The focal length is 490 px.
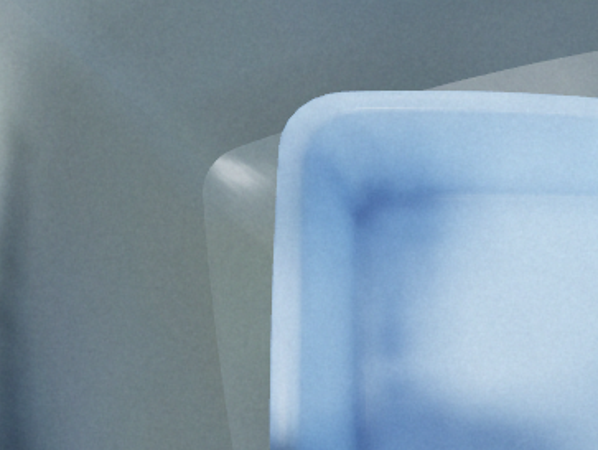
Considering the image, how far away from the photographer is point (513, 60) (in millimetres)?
195

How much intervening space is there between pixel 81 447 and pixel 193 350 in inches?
2.91

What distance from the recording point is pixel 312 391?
0.11 metres

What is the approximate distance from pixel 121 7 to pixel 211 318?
13.1 cm

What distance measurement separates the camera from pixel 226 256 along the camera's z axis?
22.5 centimetres

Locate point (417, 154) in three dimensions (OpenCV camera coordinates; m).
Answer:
(0.032, -0.020, 0.131)

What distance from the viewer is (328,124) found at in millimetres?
124

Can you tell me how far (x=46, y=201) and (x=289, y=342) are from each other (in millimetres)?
86

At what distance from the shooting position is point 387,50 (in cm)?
18.6

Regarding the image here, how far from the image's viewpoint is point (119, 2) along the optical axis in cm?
14.5

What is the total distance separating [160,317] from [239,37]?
0.11 m

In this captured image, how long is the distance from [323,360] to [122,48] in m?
0.13

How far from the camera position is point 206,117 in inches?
8.31

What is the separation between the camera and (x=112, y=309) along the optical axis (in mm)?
150

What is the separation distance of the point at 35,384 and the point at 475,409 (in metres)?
0.12

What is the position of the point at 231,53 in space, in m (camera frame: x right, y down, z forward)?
(-0.026, -0.065, 0.177)

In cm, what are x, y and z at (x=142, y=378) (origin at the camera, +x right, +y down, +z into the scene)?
(-5.3, 5.0, 15.3)

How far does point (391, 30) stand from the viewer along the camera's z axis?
6.92 inches
